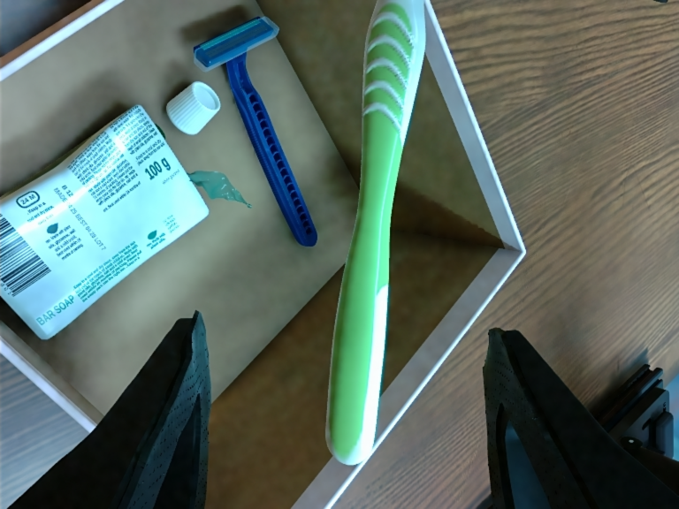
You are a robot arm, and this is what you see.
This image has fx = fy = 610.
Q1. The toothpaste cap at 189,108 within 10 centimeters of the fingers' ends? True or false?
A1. False

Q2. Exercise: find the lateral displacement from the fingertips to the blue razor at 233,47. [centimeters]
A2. 4.8 centimeters left

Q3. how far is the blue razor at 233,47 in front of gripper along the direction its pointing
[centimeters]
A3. 18.9 centimeters

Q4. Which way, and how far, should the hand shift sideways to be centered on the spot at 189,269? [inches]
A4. 2.9 inches left

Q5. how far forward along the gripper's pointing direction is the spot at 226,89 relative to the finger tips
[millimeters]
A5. 198 millimeters

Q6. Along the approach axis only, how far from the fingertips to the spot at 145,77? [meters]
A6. 0.178 meters

